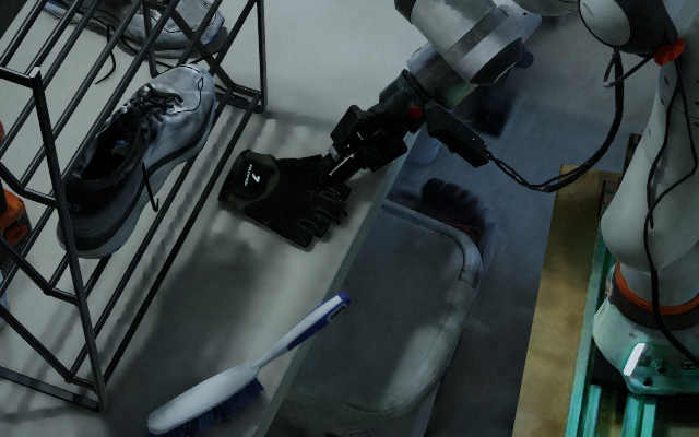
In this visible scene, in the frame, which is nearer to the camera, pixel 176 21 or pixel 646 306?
pixel 646 306

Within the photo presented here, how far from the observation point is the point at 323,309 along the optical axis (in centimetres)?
223.2

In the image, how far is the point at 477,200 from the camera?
10.730ft

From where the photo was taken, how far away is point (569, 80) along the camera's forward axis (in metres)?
3.70

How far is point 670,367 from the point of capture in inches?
93.31

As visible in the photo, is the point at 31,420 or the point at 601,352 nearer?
the point at 31,420

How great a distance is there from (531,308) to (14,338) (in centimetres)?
131.2

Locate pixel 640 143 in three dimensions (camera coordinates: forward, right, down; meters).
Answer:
(2.093, 0.339, -0.087)

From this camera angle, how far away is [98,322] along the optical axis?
7.484 feet

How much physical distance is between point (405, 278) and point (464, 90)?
423 mm

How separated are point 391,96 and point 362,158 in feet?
0.36

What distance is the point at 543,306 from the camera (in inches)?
99.35

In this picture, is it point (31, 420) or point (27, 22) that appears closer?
point (27, 22)

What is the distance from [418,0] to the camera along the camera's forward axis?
2249 millimetres

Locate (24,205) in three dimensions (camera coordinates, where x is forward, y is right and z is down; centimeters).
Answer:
(236.6, -42.8, -1.7)

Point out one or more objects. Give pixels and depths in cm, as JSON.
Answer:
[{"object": "black wire rack", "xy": [58, 197], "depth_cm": 187.7}, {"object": "black glove", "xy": [301, 205], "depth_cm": 241.6}]

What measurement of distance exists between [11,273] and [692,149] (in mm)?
828

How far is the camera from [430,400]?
2.95m
